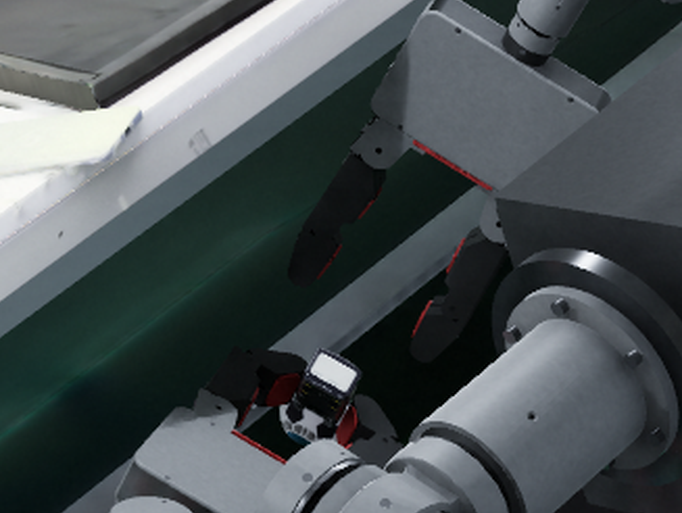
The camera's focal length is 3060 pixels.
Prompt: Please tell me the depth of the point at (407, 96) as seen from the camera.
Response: Maybe 2.59 meters.

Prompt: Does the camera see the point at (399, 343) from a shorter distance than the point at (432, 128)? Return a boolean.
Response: false

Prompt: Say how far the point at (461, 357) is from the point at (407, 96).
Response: About 0.45 meters apart.

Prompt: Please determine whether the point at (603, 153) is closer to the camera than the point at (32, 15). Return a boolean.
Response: true

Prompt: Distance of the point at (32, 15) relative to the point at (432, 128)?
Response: About 0.35 meters.

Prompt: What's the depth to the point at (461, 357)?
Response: It's roughly 2.97 meters from the lens.

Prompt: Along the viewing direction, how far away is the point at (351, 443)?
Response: 2.65 meters, roughly.

